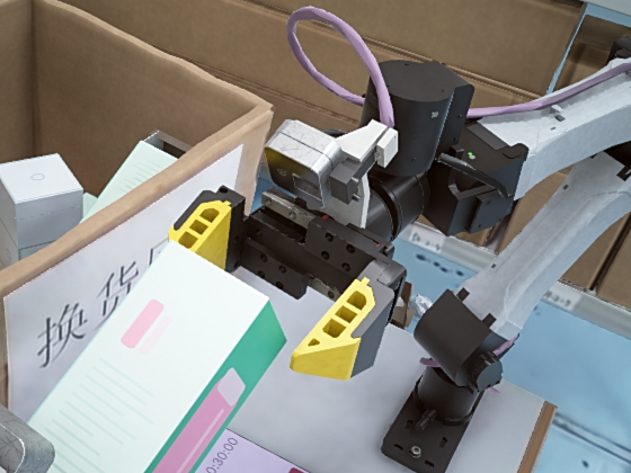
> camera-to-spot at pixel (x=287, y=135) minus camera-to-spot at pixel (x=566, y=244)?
approximately -297 millimetres
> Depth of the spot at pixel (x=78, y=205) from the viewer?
approximately 776 millimetres
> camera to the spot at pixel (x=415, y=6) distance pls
approximately 1228 millimetres
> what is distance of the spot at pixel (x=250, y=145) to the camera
approximately 792 millimetres
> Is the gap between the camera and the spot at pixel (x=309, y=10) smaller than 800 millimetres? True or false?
true
